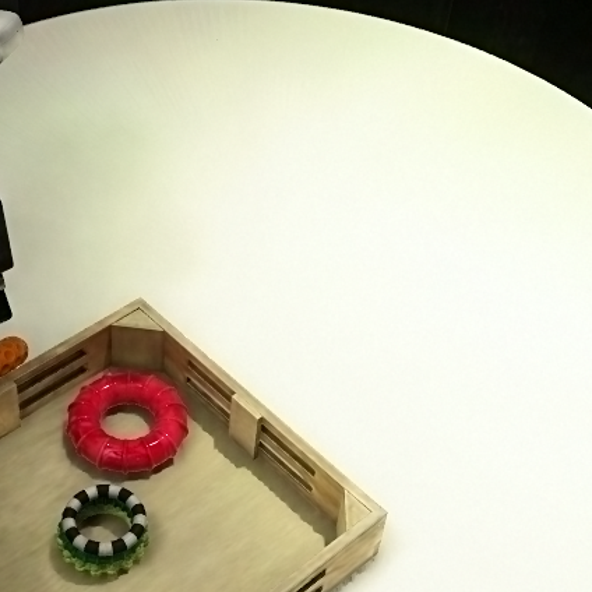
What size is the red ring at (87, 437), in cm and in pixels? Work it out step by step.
True size ≈ 9.2 cm
Edge pixels: (77, 450), (177, 394)
Size in the image = √((177 - 77)² + (450 - 394)²) = 115 px
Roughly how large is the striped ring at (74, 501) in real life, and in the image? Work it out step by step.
True size ≈ 6.0 cm
Edge pixels: (61, 520), (146, 520)
Size in the image = 146 - 61 = 85 px
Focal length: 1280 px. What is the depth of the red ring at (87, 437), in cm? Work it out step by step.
Distance from the camera = focal length × true size / size in the image = 1280 × 9.2 / 115 = 102.4 cm
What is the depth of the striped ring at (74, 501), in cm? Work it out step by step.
Distance from the camera = focal length × true size / size in the image = 1280 × 6.0 / 85 = 90.4 cm
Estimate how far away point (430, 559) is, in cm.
97.2
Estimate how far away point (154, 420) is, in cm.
103.1
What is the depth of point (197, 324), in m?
1.109
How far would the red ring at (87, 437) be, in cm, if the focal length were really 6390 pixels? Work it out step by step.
Distance from the camera = focal length × true size / size in the image = 6390 × 9.2 / 115 = 511.2 cm
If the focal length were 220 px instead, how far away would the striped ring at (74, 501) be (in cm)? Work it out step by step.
Distance from the camera = focal length × true size / size in the image = 220 × 6.0 / 85 = 15.5 cm
